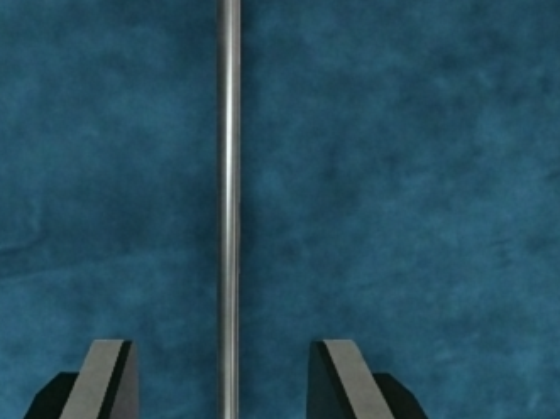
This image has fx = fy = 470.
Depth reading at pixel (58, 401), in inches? 2.8 in
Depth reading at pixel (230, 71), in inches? 3.2 in
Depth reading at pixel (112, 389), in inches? 2.7 in
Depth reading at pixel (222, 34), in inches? 3.1 in
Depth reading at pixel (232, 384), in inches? 4.0 in
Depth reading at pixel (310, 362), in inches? 3.5 in
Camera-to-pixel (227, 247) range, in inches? 3.6 in
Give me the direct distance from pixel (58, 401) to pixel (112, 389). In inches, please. 0.4 in
